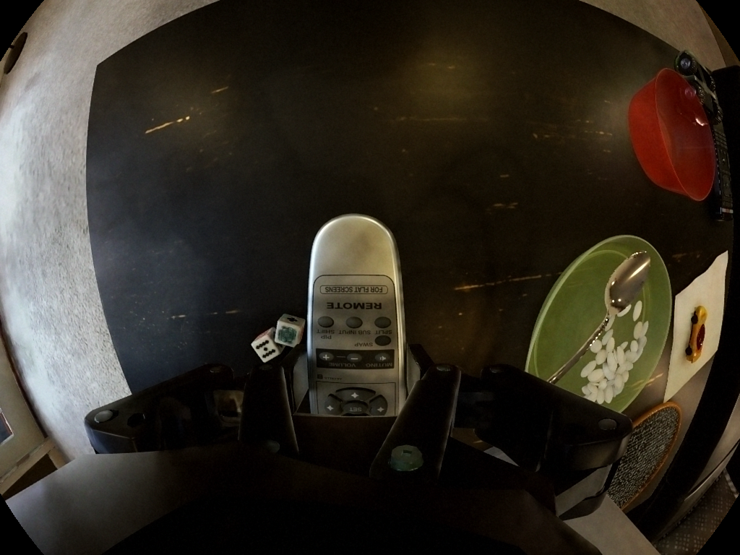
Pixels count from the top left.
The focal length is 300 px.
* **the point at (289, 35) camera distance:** 6.2 inches
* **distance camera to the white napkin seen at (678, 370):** 8.6 inches
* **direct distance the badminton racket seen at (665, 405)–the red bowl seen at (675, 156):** 12.0 inches
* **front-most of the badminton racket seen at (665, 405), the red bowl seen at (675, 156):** the red bowl
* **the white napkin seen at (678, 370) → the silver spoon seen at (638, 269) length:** 8.5 inches
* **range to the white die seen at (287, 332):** 7.1 inches
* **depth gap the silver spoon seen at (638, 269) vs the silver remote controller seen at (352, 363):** 2.2 inches
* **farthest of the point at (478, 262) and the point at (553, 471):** the point at (478, 262)
